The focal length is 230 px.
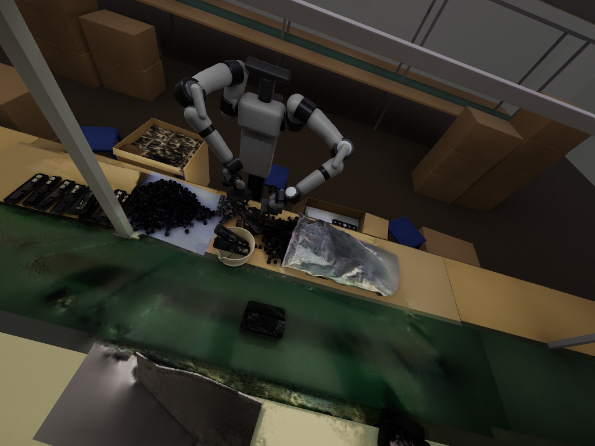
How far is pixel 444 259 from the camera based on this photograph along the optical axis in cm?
147.1

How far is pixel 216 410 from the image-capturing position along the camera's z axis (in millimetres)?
769

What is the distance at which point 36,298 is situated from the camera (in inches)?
32.80

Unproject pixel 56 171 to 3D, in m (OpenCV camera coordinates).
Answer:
(-1.175, -0.253, 1.135)

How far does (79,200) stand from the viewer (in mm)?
1053

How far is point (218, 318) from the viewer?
0.943 metres

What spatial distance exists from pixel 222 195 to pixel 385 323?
1.075 metres

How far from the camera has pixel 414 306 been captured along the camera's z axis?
3.967 ft

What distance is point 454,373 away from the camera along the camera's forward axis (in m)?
1.052

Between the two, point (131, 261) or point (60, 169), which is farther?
point (60, 169)

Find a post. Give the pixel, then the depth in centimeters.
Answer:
(44, 91), 54.5 centimeters

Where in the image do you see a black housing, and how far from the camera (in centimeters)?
[273, 327], 93.2 centimeters

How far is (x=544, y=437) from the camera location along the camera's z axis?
98.6cm

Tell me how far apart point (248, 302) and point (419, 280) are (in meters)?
0.956

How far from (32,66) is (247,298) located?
91.6 cm

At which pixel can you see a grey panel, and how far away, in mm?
(206, 403), 773 mm

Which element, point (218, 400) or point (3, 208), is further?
point (3, 208)

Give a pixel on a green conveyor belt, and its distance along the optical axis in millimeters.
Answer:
(456,364), 1079 millimeters

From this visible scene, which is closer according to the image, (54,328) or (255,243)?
(54,328)

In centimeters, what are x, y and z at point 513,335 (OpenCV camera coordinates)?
(116.4, 60.6, 125.8)

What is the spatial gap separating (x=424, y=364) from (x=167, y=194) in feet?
4.767
